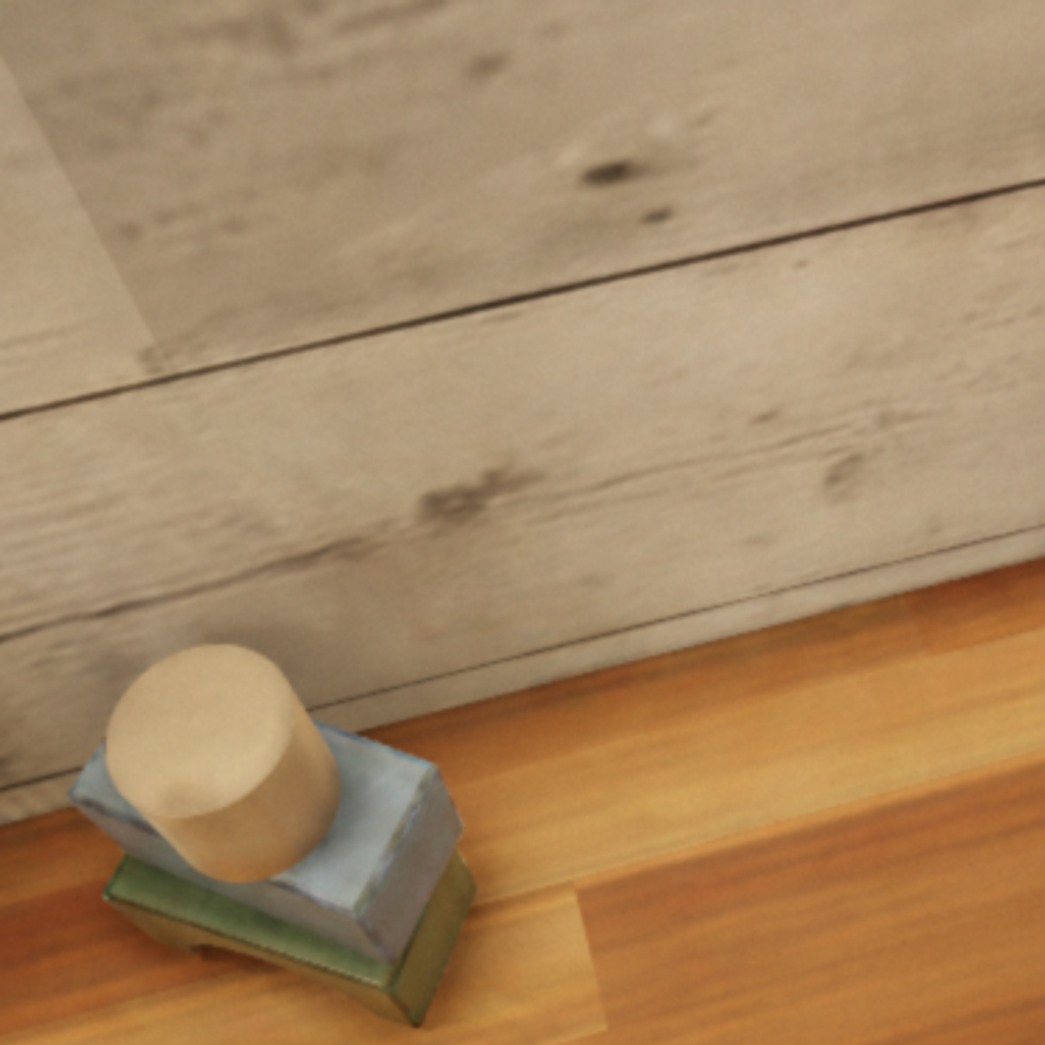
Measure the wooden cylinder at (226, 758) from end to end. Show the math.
Actual span ≈ 4.0 cm
Endpoints: (143, 675), (316, 848)
Apparent span = √((316 − 143)² + (848 − 675)²) = 245 px
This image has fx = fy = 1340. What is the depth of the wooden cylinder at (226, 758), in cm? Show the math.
Distance = focal length × actual span ÷ apparent span = 1340 × 4.0 ÷ 245 = 21.9 cm
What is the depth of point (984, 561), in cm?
31.2
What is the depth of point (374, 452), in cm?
22.5
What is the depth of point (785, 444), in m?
0.254
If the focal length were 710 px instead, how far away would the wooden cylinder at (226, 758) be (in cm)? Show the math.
Distance = focal length × actual span ÷ apparent span = 710 × 4.0 ÷ 245 = 11.6 cm
